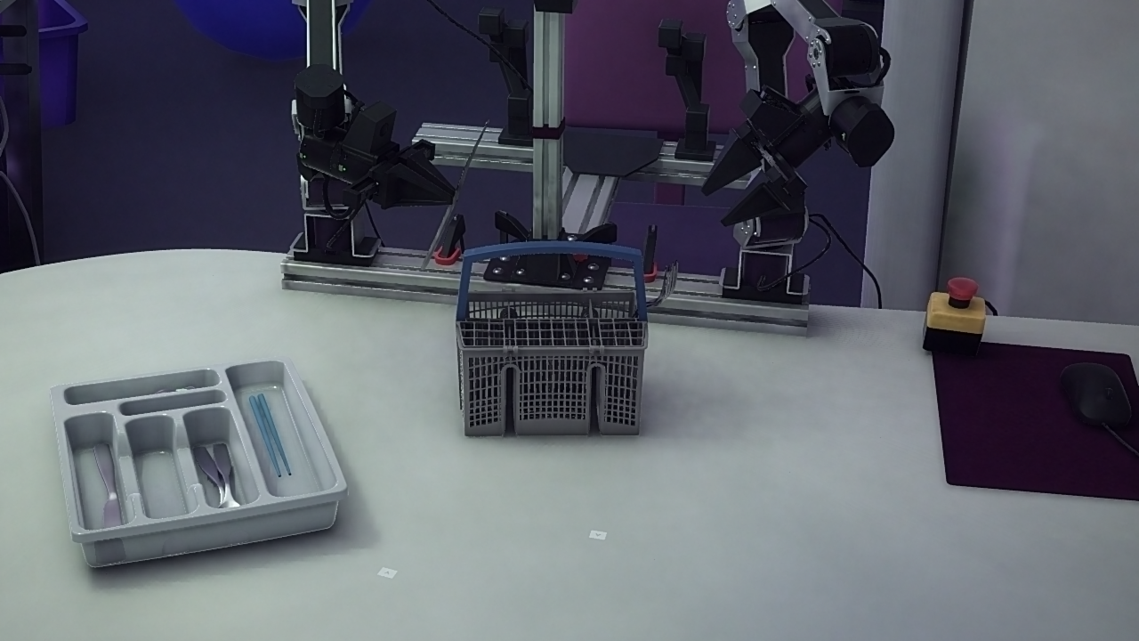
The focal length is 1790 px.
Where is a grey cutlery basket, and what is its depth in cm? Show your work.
Location: (611, 346)
Endpoints: (551, 241), (552, 435)
Apparent size = √((552 - 551)² + (435 - 241)²) = 194 px
True size ≈ 23.1 cm
Distance from the camera = focal length × true size / apparent size = 1790 × 23.1 / 194 = 213.1 cm
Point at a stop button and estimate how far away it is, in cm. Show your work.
Location: (958, 319)
Endpoints: (950, 353), (960, 277)
Apparent size = √((960 - 950)² + (353 - 277)²) = 77 px
True size ≈ 9.8 cm
Distance from the camera = focal length × true size / apparent size = 1790 × 9.8 / 77 = 227.8 cm
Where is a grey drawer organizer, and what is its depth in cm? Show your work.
Location: (155, 492)
Endpoints: (62, 478), (328, 438)
Apparent size = √((328 - 62)² + (478 - 438)²) = 269 px
True size ≈ 28.7 cm
Distance from the camera = focal length × true size / apparent size = 1790 × 28.7 / 269 = 191.0 cm
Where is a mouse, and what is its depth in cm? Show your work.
Location: (1090, 399)
Endpoints: (1072, 406), (1121, 384)
Apparent size = √((1121 - 1072)² + (406 - 384)²) = 54 px
True size ≈ 6.6 cm
Distance from the camera = focal length × true size / apparent size = 1790 × 6.6 / 54 = 218.8 cm
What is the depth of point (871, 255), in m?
3.380
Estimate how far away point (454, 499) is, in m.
1.991
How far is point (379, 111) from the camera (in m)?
2.081
